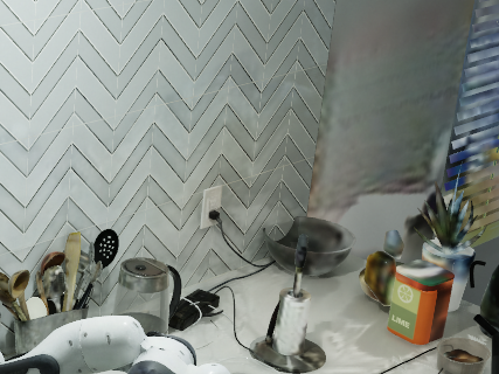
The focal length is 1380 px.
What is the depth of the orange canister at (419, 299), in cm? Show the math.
Actual size ≈ 23.5 cm
Edges: (412, 343), (427, 260)
Apparent size = √((427 - 412)² + (343 - 260)²) = 84 px
Distance from the camera = focal length × actual size / apparent size = 1380 × 23.5 / 84 = 386.1 cm
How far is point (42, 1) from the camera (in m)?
3.274
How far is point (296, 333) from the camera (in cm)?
362.0
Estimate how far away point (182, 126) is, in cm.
378.3
